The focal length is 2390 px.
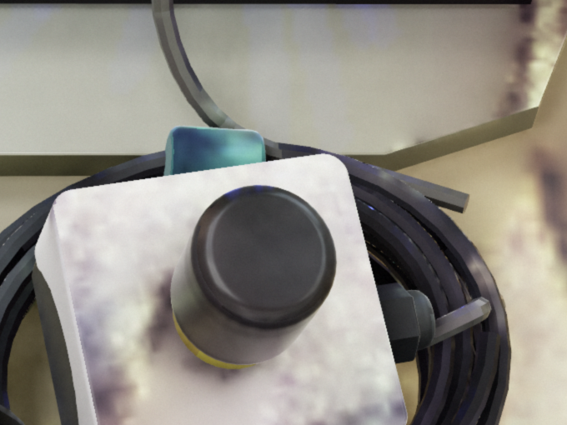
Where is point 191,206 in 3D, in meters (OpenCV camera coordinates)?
(-0.023, -0.002, 0.586)

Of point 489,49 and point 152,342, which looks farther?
point 489,49

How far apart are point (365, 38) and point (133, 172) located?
86mm

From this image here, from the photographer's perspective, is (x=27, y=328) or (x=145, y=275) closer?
(x=145, y=275)

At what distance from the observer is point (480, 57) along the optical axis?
69.3 centimetres

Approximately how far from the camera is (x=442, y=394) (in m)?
0.62

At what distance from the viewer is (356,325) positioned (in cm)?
58.5

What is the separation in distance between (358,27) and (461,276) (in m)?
0.09

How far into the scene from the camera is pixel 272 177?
59.4cm

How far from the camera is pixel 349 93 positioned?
0.69 metres

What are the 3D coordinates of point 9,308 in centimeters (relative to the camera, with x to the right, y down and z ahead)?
(-7.3, 2.6, 63.8)

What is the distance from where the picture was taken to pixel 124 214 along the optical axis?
58.2cm

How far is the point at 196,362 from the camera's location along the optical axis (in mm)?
573

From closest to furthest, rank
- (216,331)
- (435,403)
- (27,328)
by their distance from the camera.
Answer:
(216,331)
(435,403)
(27,328)

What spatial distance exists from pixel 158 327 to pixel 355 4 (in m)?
0.16

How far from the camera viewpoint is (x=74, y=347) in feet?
1.88

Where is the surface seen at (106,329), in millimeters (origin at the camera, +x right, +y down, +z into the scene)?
(-42, 28, 571)

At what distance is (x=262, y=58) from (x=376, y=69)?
33 mm

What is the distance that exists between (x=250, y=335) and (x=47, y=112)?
16.2 centimetres

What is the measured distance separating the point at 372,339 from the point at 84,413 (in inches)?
2.85

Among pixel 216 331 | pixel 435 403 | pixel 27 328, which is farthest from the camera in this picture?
pixel 27 328

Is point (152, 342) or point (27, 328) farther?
point (27, 328)

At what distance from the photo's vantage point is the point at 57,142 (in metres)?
0.68
